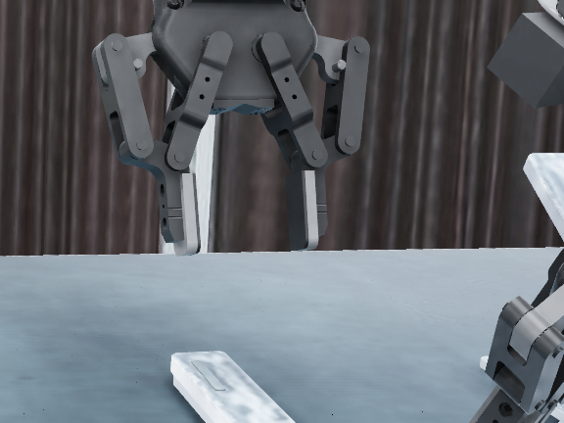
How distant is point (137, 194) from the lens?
140.3 centimetres

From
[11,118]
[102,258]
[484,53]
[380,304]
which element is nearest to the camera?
[380,304]

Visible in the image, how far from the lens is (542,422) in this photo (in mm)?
623

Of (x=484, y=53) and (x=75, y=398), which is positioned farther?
(x=484, y=53)

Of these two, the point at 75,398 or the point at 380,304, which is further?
the point at 380,304

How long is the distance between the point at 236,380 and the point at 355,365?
0.11 metres

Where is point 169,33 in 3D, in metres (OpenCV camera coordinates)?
(-0.053, -0.084, 0.704)

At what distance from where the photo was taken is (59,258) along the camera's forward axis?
3.204ft

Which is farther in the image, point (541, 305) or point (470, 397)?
point (470, 397)

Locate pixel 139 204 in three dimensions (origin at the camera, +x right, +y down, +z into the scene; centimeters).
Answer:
(-13.5, -0.7, 140.8)

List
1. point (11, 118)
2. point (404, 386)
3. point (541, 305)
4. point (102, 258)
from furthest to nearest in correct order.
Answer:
point (11, 118) > point (102, 258) > point (404, 386) > point (541, 305)

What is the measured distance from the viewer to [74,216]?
133.4 centimetres

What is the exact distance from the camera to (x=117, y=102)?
0.69 meters

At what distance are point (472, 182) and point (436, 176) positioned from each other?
40 mm

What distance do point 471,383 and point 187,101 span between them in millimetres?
213

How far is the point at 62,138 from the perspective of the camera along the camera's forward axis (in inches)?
51.17

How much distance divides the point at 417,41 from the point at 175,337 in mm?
733

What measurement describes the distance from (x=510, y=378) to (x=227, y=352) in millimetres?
240

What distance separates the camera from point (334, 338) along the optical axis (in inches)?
32.86

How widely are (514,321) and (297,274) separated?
0.43m

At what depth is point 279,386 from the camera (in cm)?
74.6

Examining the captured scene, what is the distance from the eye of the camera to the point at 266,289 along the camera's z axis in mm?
931

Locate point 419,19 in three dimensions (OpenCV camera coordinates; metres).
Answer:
(0.137, -0.191, 1.478)
